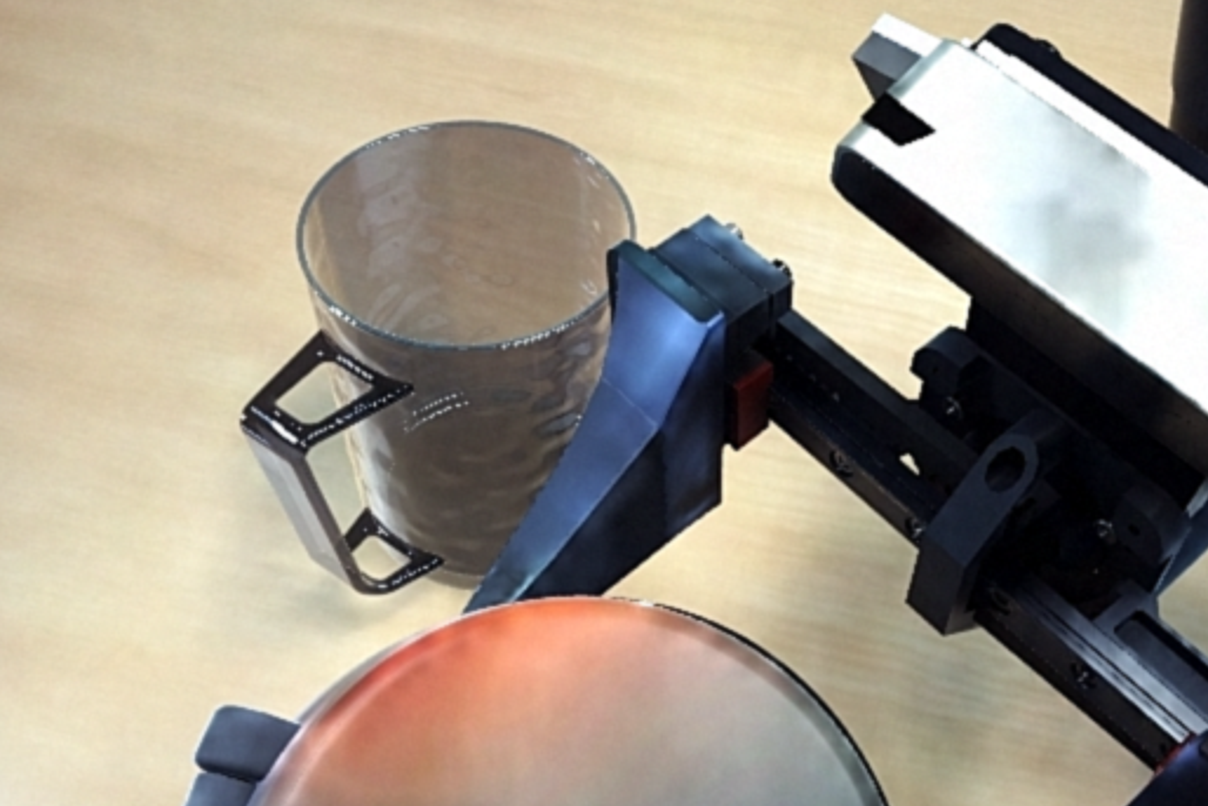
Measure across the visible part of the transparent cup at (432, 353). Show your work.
Real span ≈ 12.3 cm
Endpoints: (363, 594), (500, 122)
Span in the image = √((500 − 363)² + (594 − 122)²) = 491 px
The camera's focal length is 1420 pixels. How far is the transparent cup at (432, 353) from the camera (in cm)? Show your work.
Depth = focal length × real span ÷ span in the image = 1420 × 12.3 ÷ 491 = 35.6 cm
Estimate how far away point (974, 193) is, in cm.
18.0
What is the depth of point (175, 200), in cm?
46.6
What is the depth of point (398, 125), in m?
0.497
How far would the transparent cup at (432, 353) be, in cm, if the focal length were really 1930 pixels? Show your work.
Depth = focal length × real span ÷ span in the image = 1930 × 12.3 ÷ 491 = 48.3 cm
